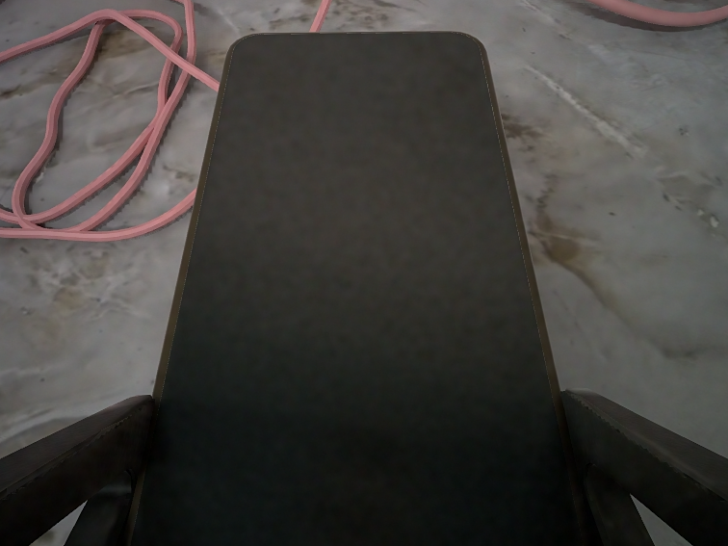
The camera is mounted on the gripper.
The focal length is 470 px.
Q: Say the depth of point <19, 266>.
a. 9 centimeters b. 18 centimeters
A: b
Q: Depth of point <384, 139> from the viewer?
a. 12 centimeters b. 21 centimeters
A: a
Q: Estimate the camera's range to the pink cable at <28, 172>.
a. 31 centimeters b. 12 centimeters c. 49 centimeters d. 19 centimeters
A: d
